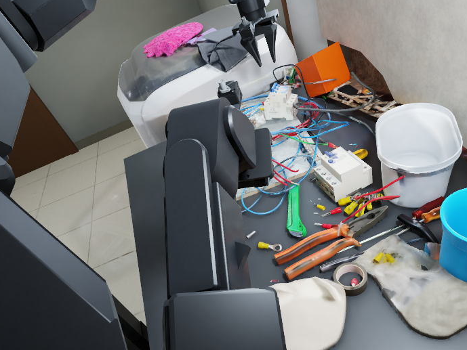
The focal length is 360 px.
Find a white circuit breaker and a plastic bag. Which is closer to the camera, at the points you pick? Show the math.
White circuit breaker: pixel (339, 179), depth ≈ 68.2 cm
Plastic bag: pixel (439, 302), depth ≈ 49.5 cm
Comparison: 49.5 < 68.2
Answer: plastic bag
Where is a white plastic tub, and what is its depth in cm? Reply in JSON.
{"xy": [428, 141], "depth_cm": 71.3}
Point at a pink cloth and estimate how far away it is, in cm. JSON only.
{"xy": [166, 43], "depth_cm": 113.8}
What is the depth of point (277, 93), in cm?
91.8
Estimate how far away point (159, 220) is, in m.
0.832
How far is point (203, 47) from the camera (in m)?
1.057
